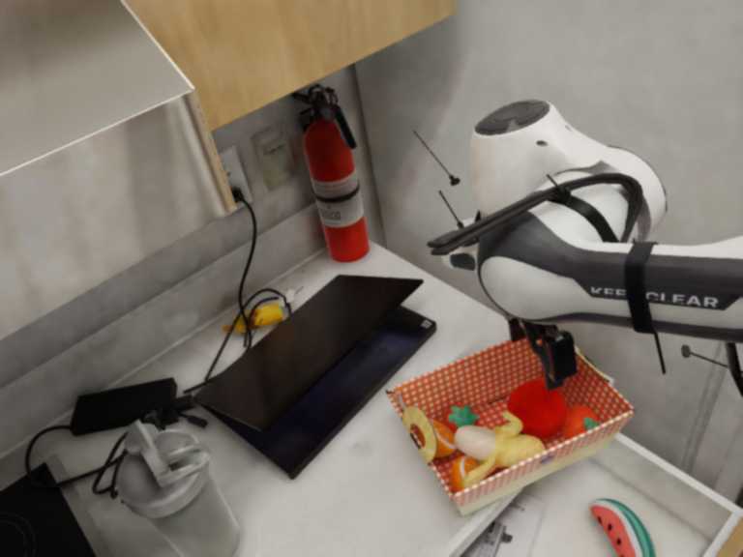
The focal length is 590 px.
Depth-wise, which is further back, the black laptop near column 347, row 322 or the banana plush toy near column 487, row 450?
black laptop
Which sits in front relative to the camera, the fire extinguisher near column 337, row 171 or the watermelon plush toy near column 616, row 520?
watermelon plush toy
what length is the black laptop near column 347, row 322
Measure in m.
0.360
